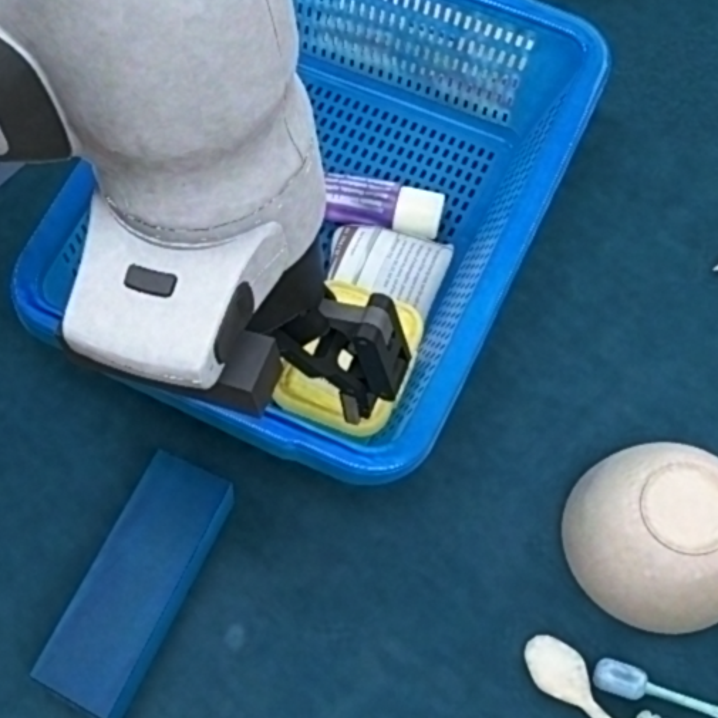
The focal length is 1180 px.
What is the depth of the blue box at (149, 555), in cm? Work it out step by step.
Actual size ≈ 16.0 cm
Opposite edges: (69, 706), (198, 466)
Apparent size = sqrt((198 - 69)^2 + (706 - 466)^2) = 272 px
Distance from the camera = focal length * actual size / apparent size = 1180 * 16.0 / 272 = 69.4 cm
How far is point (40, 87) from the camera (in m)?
0.398
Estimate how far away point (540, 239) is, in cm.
81.8
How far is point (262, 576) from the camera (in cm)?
73.4
